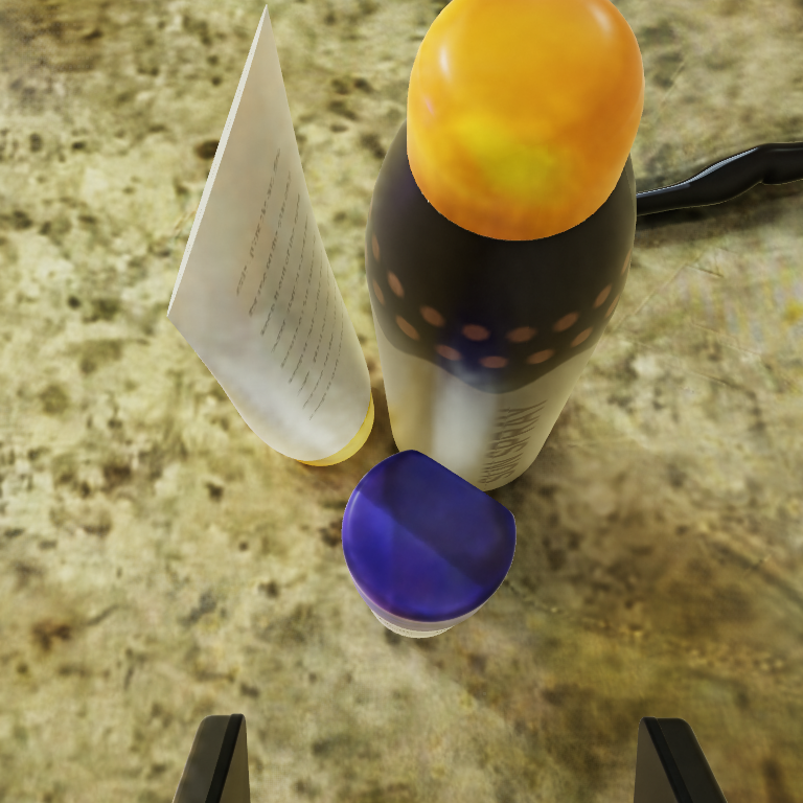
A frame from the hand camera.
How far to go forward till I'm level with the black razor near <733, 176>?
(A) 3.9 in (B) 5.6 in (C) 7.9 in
C

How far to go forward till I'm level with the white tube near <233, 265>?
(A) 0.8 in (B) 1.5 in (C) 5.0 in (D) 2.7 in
B

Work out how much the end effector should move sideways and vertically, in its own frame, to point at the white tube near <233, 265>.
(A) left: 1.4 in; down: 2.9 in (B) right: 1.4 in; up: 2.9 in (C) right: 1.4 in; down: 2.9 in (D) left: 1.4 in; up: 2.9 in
D

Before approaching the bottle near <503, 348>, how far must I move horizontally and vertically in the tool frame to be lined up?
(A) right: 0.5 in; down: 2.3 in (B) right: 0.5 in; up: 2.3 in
B

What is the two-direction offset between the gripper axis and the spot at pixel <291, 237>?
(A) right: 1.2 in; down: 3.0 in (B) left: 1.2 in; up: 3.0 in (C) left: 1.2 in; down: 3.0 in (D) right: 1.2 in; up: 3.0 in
B

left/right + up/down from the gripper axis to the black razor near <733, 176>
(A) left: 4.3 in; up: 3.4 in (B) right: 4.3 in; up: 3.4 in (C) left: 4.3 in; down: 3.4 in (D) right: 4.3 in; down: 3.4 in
B

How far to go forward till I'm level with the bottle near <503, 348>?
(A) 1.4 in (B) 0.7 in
A

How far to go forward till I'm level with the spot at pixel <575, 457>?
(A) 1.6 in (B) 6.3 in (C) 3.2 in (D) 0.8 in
B

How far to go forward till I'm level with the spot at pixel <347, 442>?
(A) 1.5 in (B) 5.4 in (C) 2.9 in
B

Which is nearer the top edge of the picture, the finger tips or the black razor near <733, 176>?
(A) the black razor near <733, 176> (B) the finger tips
A

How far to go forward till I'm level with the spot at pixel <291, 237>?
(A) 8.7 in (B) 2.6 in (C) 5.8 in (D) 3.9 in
B

